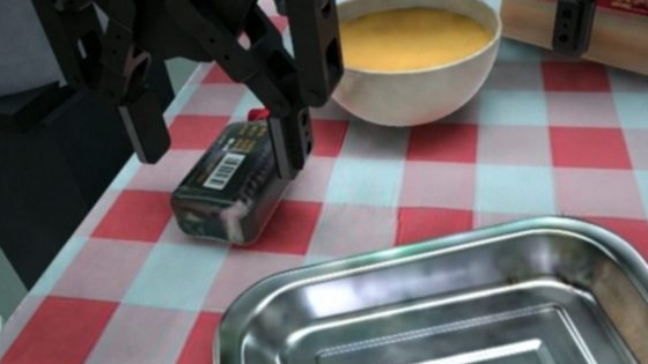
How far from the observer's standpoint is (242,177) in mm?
306

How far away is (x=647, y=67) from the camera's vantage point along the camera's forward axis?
38.2cm

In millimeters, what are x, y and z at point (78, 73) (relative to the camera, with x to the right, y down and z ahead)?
(-119, -53, 294)

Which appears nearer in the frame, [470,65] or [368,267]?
[368,267]

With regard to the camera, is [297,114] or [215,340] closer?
[215,340]

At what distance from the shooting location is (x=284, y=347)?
0.25 metres

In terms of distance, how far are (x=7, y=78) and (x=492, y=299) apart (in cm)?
36.6

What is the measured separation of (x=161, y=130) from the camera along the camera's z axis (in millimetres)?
326

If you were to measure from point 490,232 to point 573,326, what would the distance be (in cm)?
5.2

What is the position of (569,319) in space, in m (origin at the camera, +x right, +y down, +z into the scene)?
(0.102, 0.057, 0.249)

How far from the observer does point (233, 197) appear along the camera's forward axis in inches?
11.60

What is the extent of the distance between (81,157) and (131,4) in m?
0.25

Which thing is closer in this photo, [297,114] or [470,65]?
[297,114]

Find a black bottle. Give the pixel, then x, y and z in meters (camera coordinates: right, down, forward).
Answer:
(219, 193), at (-0.052, 0.006, 0.298)

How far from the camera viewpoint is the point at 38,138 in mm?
445

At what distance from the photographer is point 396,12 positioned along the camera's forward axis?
1.345 ft

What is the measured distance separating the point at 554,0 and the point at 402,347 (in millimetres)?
284

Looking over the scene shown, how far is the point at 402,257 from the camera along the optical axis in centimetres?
26.7
